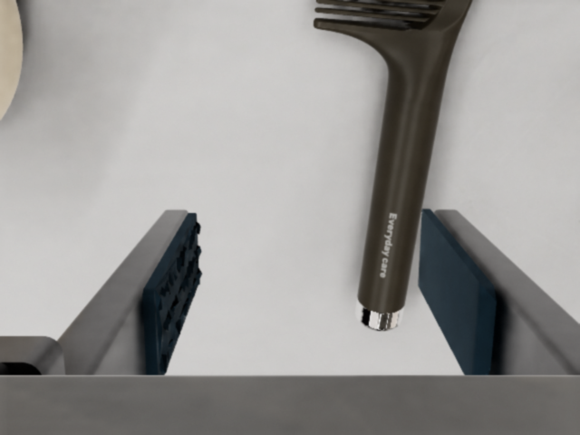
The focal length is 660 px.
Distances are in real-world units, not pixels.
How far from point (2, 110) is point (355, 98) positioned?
0.393 feet

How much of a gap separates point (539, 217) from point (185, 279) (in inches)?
6.28

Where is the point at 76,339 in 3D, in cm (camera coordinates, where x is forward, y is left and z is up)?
(9.1, 3.0, -1.7)

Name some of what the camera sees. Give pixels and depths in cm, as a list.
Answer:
- dark brown comb (430, 44): 20.3 cm

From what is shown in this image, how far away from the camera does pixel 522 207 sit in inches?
9.65

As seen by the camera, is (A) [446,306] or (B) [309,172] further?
(B) [309,172]

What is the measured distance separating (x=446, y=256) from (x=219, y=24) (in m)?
0.12

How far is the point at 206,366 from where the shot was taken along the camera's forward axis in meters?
0.30

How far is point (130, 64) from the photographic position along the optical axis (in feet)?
0.75

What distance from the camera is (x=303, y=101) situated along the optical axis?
0.23 m

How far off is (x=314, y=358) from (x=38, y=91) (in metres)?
0.16

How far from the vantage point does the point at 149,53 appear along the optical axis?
0.23 meters

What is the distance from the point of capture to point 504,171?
0.782ft

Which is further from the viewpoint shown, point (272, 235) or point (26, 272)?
point (26, 272)

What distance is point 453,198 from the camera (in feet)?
0.81

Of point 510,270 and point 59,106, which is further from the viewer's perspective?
point 59,106

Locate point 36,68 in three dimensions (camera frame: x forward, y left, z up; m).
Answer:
(0.234, 0.090, 0.053)

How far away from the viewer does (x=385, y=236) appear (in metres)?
0.23
